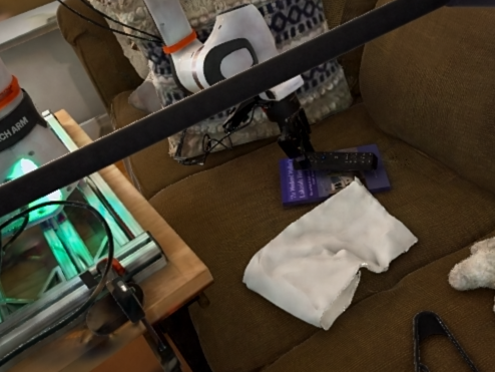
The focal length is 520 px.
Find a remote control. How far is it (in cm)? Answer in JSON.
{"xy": [360, 159], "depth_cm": 109.5}
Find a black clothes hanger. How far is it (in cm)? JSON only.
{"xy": [426, 322], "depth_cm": 81.3}
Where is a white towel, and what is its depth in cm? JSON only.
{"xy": [328, 271], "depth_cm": 88.1}
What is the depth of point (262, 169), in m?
1.202
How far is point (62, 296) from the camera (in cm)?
64.2
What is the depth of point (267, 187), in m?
1.146
